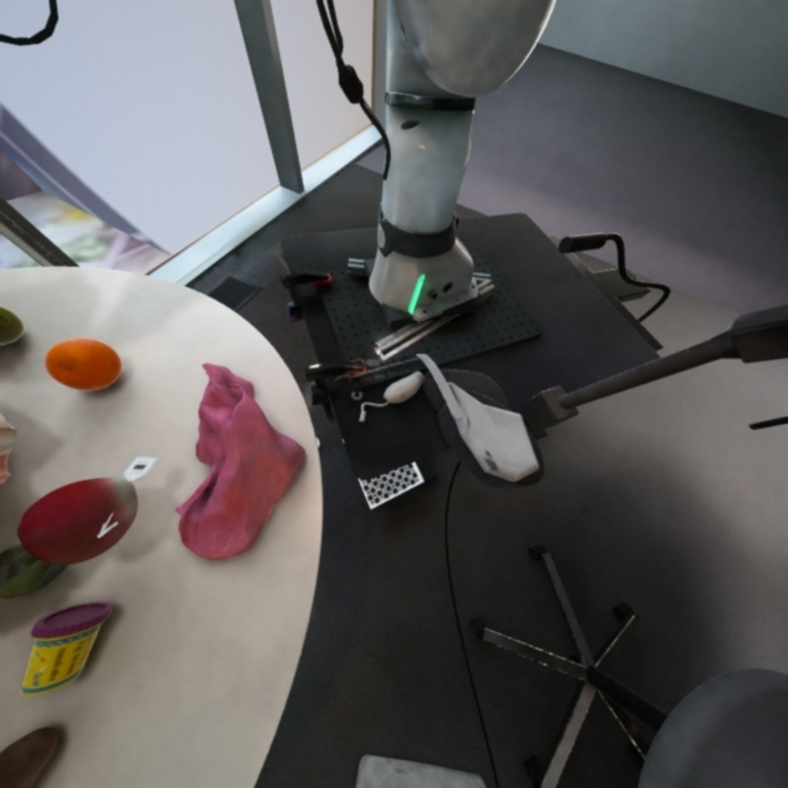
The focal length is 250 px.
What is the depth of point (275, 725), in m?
0.267
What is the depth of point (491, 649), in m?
0.906
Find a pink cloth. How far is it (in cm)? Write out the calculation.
Pixel: (249, 438)
Edges: (226, 558), (255, 401)
Size in pixels = √((255 − 226)² + (558 − 401)²) = 160 px
Physical size ≈ 19.9 cm
Distance from the camera = focal length × physical size / size in pixels = 250 × 19.9 / 160 = 31.1 cm
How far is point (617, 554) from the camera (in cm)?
108.8
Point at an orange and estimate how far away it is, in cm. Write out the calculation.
Pixel: (86, 363)
Edges: (83, 338), (83, 390)
Size in pixels = 390 − 338 = 52 px
Physical size ≈ 7.6 cm
Distance from the camera = focal length × physical size / size in pixels = 250 × 7.6 / 52 = 36.5 cm
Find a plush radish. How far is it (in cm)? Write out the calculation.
Pixel: (79, 513)
Edges: (56, 489), (95, 557)
Size in pixels = √((95 − 56)² + (557 − 489)²) = 78 px
Physical size ≈ 7.9 cm
Distance from the camera = focal length × physical size / size in pixels = 250 × 7.9 / 78 = 25.3 cm
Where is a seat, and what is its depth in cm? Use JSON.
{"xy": [707, 746], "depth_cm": 39.0}
